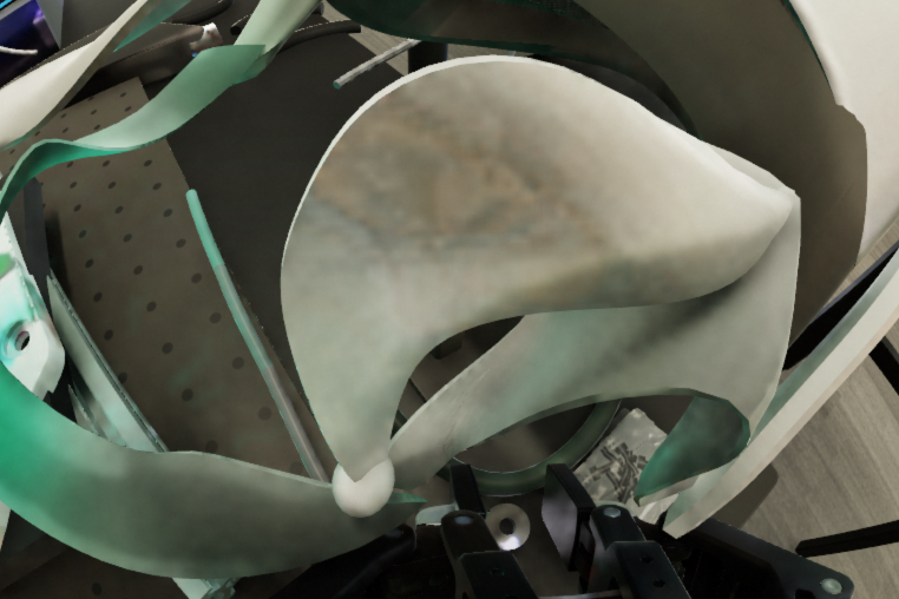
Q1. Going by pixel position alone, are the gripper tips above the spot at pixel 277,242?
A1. no

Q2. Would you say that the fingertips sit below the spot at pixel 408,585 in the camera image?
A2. no

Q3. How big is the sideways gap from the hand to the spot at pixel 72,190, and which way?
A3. left: 9.6 in

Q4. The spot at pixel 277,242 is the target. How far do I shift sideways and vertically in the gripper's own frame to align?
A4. left: 4.0 in; up: 3.6 in

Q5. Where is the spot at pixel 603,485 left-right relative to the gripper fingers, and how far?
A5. right: 1.6 in

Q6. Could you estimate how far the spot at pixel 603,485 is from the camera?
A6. about 6.8 in

